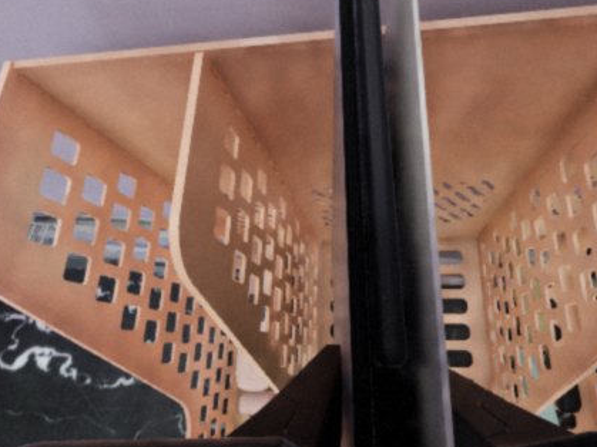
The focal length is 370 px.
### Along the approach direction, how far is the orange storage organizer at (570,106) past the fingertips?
Approx. 7.6 cm.

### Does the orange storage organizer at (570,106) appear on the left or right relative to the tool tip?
It's right for the orange storage organizer at (570,106).

